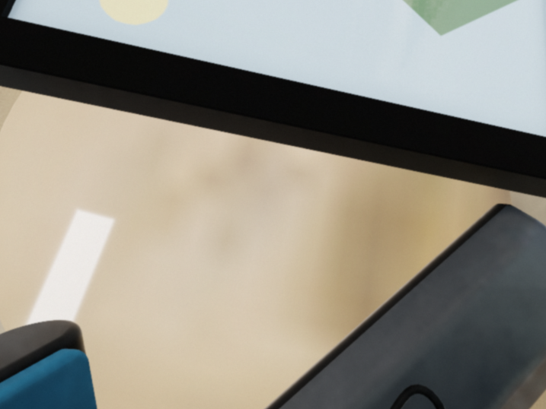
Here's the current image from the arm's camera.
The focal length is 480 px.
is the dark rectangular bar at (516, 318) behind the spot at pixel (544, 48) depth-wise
No.
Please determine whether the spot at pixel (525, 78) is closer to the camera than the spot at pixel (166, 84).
No.
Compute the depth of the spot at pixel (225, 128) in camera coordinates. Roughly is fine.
6 inches.
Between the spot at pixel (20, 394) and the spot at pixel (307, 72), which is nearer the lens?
The spot at pixel (20, 394).
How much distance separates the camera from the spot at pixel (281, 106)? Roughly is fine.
6 inches.
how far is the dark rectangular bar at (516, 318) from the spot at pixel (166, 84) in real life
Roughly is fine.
5 inches.
